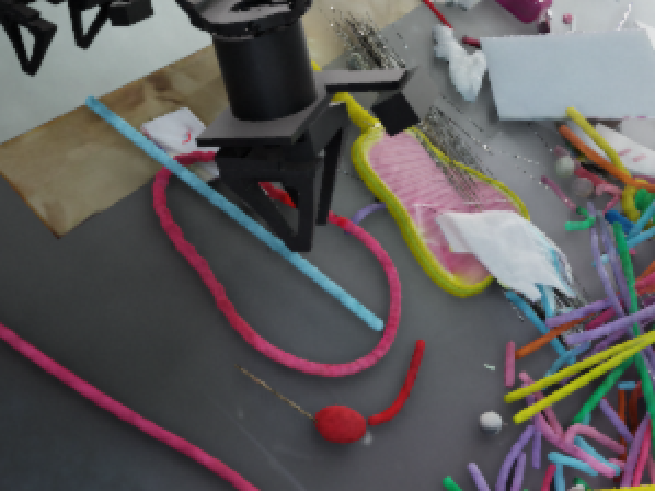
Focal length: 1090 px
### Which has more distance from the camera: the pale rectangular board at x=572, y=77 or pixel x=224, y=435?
pale rectangular board at x=572, y=77

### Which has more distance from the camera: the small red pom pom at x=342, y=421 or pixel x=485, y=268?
pixel x=485, y=268

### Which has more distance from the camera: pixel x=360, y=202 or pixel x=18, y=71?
pixel x=18, y=71

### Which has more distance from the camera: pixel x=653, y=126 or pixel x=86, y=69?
pixel x=86, y=69

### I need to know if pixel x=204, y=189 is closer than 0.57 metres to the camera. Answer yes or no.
No

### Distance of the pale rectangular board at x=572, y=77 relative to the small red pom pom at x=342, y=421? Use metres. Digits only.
0.529

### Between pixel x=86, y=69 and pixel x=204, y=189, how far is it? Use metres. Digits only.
1.225

